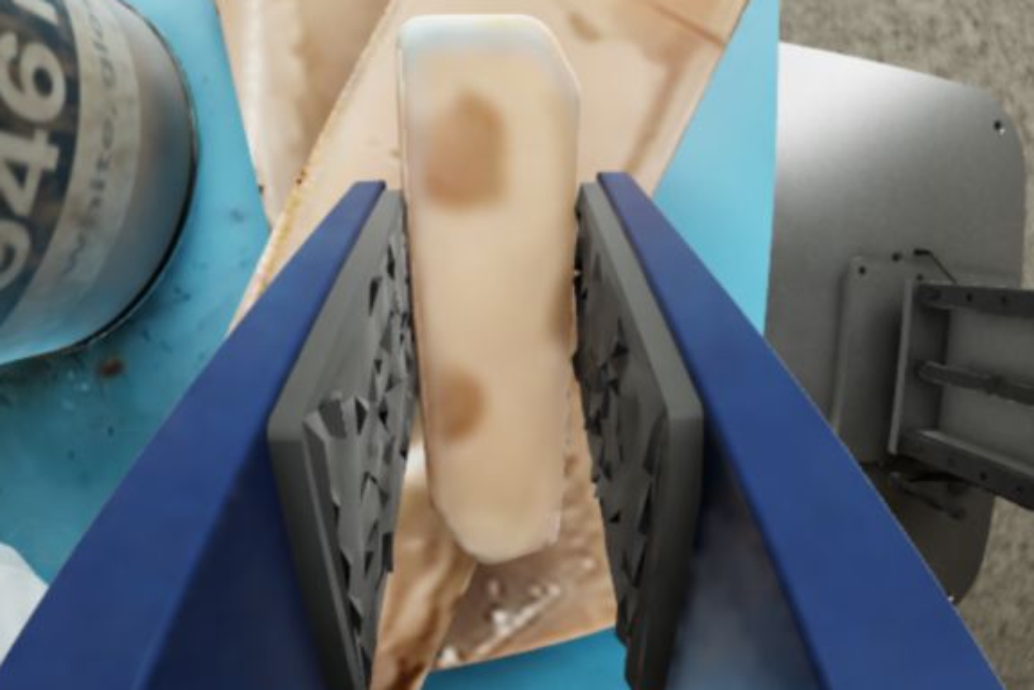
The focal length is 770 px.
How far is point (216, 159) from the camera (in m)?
0.19
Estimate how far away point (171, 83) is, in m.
0.17
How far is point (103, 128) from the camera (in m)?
0.13
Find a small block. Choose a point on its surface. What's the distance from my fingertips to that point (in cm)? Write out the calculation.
Where the fingertips would meet: pixel (495, 285), depth ≈ 9.1 cm
Small block: pixel (490, 212), depth ≈ 8.3 cm
Ahead = object depth - fingertip depth = 8.3 - 9.1 = -0.8 cm
Right of the fingertips ≈ 0.0 cm
Down from the fingertips ≈ -0.7 cm
Total distance = √(ahead² + right² + down²) = √((-0.8)² + 0.0² + (-0.7)²) = 1.1 cm
